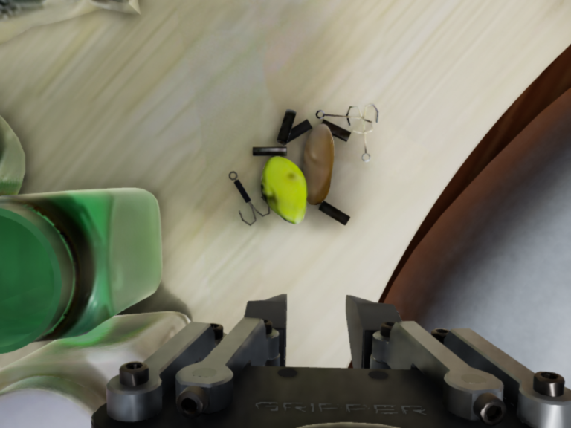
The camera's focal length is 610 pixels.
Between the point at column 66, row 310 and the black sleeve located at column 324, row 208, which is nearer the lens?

the point at column 66, row 310

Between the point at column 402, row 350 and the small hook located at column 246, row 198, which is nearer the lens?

the point at column 402, row 350

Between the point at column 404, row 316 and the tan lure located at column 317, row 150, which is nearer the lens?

the tan lure located at column 317, row 150

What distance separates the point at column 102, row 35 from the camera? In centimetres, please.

30 cm

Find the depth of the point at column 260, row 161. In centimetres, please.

30 cm

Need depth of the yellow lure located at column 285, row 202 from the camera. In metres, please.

0.29 m

